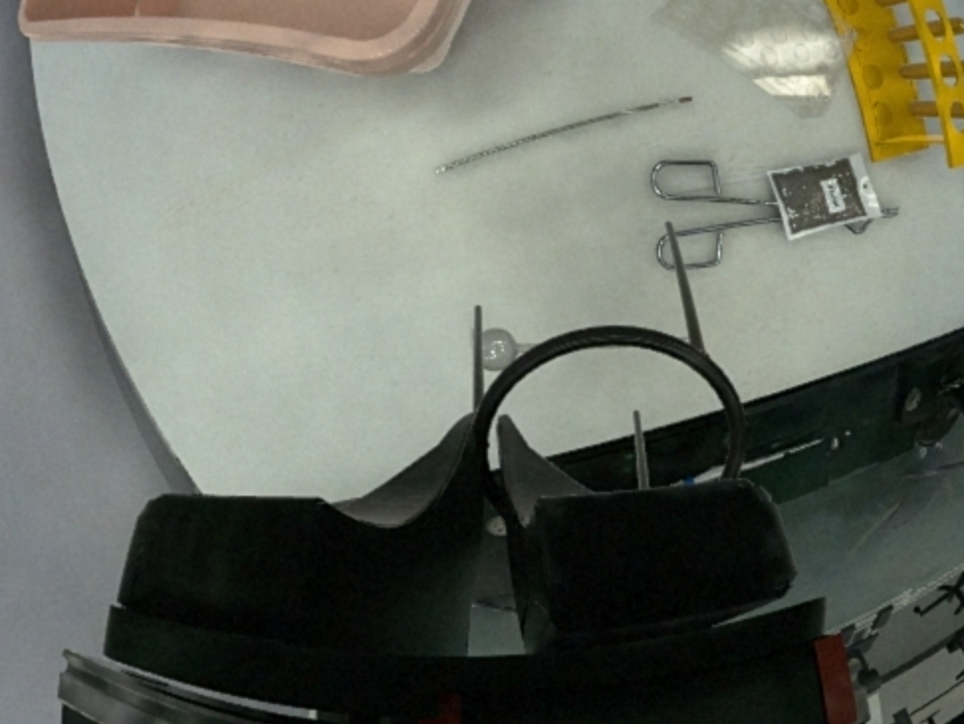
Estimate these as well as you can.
[request] Which way should I jog the tool to line it up with the glass thermometer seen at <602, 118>, left or right?
[reply] right
[request] Exercise: find the lateral displacement from the fingertips to the yellow test tube rack seen at <863, 2>. Measure in inches.
[reply] right by 11.8
[request] I need the approach-axis distance from the fingertips to the yellow test tube rack seen at <863, 2>. Measure in inches. Digits only.
[reply] 10.0
[request] Distance from the jaw tips to the glass thermometer along the approach axis in inches? Digits only.
[reply] 8.2
[request] Would moving the gripper 9 inches in its pointing direction leave it still before the small bag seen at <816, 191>? (Y/N)
[reply] N
[request] How far sideways must you move the gripper to be aligned with the small bag in inches?
[reply] right by 9.4
[request] lateral delta fingertips to the clear tube holder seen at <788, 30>
Measure in inches.
[reply] right by 7.9
[request] Along the gripper's axis, how far is the clear tube holder ahead of the jaws in inches? Digits only.
[reply] 8.2
